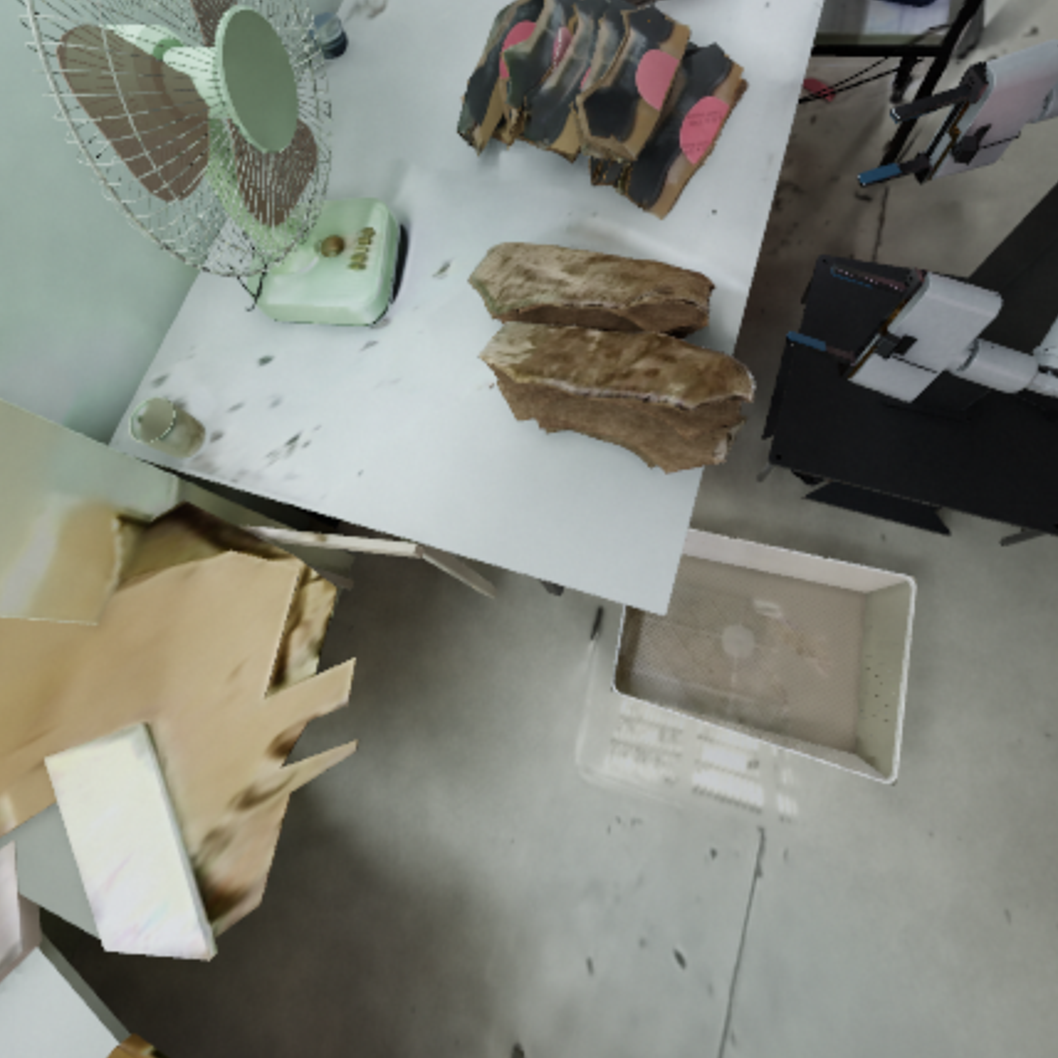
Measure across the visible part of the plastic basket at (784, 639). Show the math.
Actual span: about 43.9 cm
Edge pixels: (750, 738), (790, 550)
Span in pixels = sqrt((790 - 750)^2 + (738 - 550)^2) = 192 px
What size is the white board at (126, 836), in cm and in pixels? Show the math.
Actual span: about 29.4 cm
Edge pixels: (96, 739), (163, 956)
Span in pixels = sqrt((163 - 96)^2 + (956 - 739)^2) = 227 px
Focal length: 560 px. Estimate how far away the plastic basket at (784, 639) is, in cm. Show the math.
Depth = focal length * actual span / span in pixels = 560 * 43.9 / 192 = 128.0 cm
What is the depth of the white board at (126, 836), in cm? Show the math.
Depth = focal length * actual span / span in pixels = 560 * 29.4 / 227 = 72.5 cm
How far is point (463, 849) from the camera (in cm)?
136.7
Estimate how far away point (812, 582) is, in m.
1.420
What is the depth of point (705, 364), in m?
0.713
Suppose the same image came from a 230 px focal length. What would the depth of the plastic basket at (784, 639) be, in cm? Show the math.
Depth = focal length * actual span / span in pixels = 230 * 43.9 / 192 = 52.6 cm
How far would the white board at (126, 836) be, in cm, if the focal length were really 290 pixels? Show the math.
Depth = focal length * actual span / span in pixels = 290 * 29.4 / 227 = 37.6 cm
